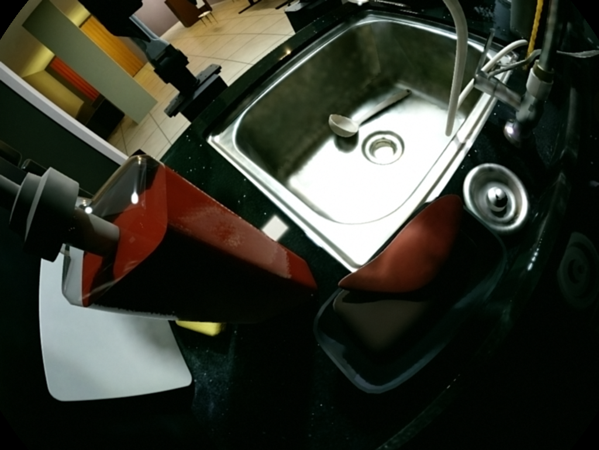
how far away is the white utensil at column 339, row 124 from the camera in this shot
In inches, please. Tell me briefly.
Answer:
Somewhere near 23.0 inches.
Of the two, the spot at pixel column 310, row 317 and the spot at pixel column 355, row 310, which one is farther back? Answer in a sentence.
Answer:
The more distant is the spot at pixel column 310, row 317.
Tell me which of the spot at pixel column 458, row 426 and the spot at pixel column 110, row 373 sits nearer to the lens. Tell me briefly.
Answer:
Going with the spot at pixel column 458, row 426.
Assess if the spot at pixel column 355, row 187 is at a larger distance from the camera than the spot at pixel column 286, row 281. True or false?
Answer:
True
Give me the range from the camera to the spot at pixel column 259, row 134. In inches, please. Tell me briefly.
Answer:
Roughly 20.0 inches from the viewpoint.
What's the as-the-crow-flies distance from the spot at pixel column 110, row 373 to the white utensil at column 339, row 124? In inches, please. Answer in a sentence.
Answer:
It comes to 26.4 inches.
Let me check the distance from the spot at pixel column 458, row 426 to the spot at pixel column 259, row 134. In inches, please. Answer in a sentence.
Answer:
It's about 22.1 inches.
